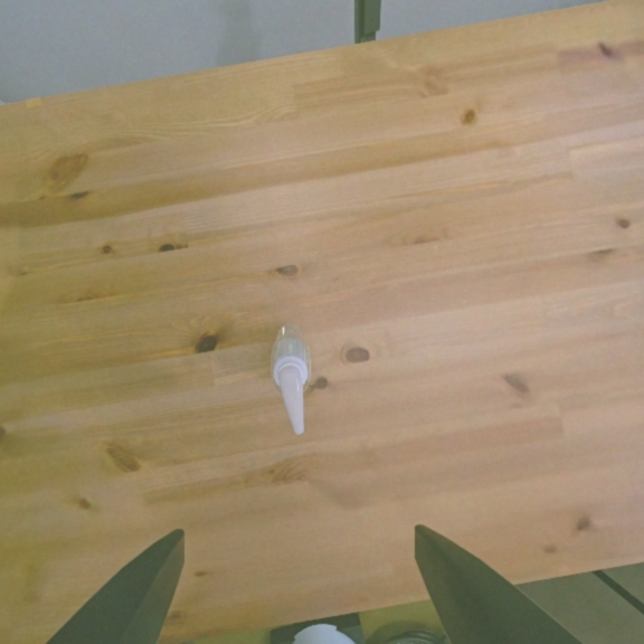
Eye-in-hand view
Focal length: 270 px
Question: In the image from the wrist camera, what shift lines the gripper up on the spot at (x=95, y=301)?
A. left 25.9 cm and up 10.7 cm
B. right 25.9 cm and down 10.7 cm
C. left 25.9 cm and down 10.7 cm
D. right 25.9 cm and up 10.7 cm
Answer: A. left 25.9 cm and up 10.7 cm

Question: does the gripper need to shift right to line up with the spot at (x=372, y=384)
A. Yes
B. No
Answer: A. Yes

Question: Please estimate how far the spot at (x=202, y=495) lies ahead of the gripper tips along its pointing axis.
A. 12.1 cm
B. 5.5 cm
C. 57.2 cm
D. 26.3 cm
Answer: D. 26.3 cm

Question: How far into the scene is the spot at (x=372, y=384), counting from the camera?
A. 35.9 cm
B. 20.3 cm
C. 63.4 cm
Answer: A. 35.9 cm

Question: From the camera, how far is the spot at (x=95, y=301)?
A. 133.1 cm
B. 68.9 cm
C. 18.5 cm
D. 35.7 cm
Answer: D. 35.7 cm

Question: How should I move, left or right, to get my gripper in line with the spot at (x=202, y=495)?
A. left
B. right
Answer: A. left

